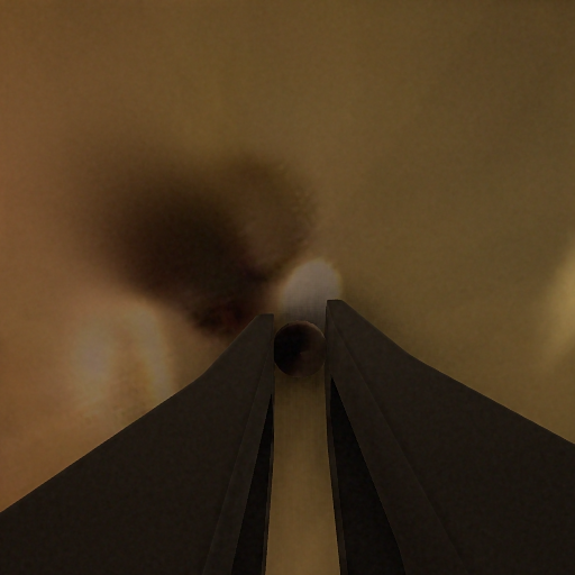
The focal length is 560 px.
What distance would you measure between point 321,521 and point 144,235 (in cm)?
6.9

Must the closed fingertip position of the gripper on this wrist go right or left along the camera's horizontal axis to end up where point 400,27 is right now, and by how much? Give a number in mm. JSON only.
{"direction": "right", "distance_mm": 18}

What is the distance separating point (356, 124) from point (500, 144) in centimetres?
2.7

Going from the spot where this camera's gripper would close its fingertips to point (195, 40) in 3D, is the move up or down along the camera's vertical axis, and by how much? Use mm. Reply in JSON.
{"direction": "up", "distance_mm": 53}

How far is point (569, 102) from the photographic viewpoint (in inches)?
4.07

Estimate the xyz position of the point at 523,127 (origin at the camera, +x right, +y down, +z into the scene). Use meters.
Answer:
(0.044, -0.030, 0.104)

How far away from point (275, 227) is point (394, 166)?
0.025 meters

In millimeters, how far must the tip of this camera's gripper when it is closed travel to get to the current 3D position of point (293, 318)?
4

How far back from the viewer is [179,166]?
0.104m

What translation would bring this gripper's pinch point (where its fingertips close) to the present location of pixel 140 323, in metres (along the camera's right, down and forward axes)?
(-0.031, -0.002, 0.005)

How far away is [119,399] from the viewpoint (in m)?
0.112

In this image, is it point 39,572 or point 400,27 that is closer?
point 39,572

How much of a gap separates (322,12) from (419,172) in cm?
3.3

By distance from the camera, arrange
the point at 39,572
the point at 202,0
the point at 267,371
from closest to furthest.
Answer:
the point at 39,572, the point at 267,371, the point at 202,0

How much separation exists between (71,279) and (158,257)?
0.059 ft

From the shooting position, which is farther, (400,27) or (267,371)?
(400,27)

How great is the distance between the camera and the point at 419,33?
100 millimetres

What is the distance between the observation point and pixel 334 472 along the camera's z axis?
0.289 feet

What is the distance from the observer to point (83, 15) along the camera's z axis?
3.94 inches

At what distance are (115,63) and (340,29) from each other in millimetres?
41

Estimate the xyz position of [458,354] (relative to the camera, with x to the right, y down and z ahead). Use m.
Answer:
(0.034, 0.013, 0.110)

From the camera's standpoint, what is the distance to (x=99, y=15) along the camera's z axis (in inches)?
3.94

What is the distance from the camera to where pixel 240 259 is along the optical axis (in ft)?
0.346

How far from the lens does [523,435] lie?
46 mm

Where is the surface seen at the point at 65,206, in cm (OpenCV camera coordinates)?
(-4.2, -1.5, 10.6)

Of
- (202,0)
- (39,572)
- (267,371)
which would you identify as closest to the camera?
(39,572)
